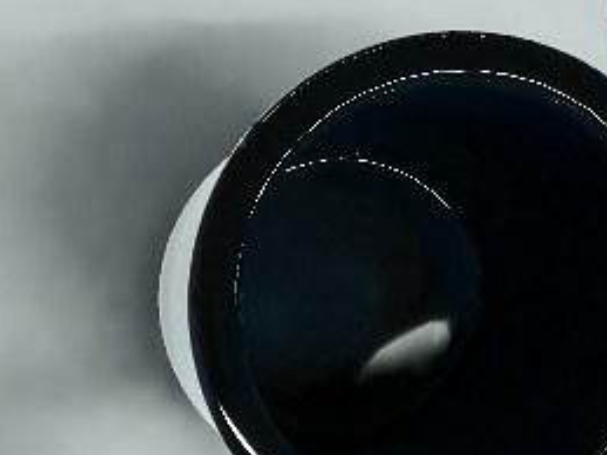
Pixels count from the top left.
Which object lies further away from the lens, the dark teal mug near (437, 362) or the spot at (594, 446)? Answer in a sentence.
Looking at the dark teal mug near (437, 362) and the spot at (594, 446), the one further back is the dark teal mug near (437, 362).

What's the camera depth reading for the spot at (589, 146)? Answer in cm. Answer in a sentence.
The depth of the spot at (589, 146) is 19.7cm.

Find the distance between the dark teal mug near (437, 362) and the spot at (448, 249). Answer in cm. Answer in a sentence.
The spot at (448, 249) lies at a distance from the dark teal mug near (437, 362) of about 3.1cm.

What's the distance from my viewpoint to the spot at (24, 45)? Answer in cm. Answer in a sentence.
Relative to the camera, the spot at (24, 45) sits at a depth of 25.3cm.

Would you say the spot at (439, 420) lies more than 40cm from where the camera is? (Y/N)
N

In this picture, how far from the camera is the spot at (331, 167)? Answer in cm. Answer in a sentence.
The spot at (331, 167) lies at roughly 25.9cm from the camera.

